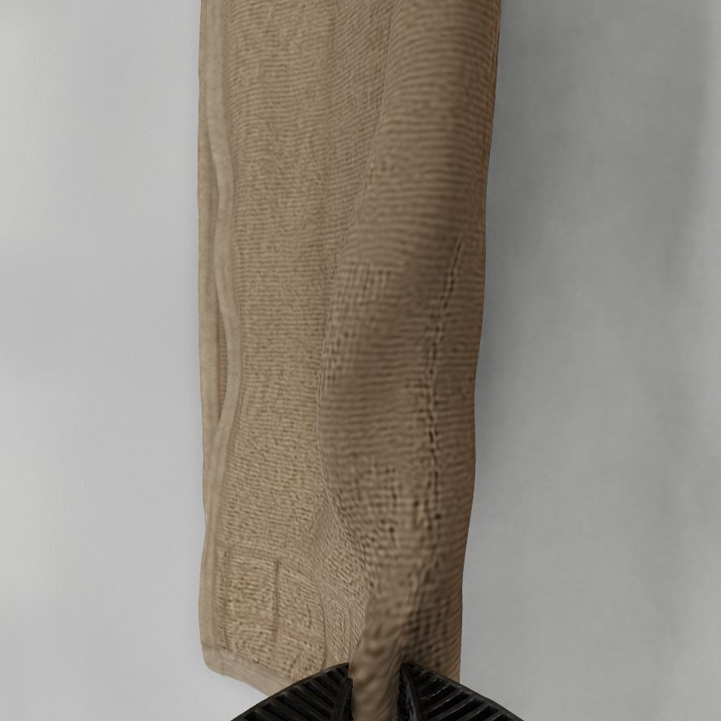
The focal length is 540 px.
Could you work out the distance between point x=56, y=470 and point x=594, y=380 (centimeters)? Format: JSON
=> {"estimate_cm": 32.4}
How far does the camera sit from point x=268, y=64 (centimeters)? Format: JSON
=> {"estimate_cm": 22.4}
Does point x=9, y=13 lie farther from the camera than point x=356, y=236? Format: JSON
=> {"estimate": true}
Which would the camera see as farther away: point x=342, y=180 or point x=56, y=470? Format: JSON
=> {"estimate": "point x=56, y=470"}
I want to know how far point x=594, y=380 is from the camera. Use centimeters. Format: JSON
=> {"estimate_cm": 18.2}
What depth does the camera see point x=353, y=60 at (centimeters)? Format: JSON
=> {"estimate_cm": 20.1}
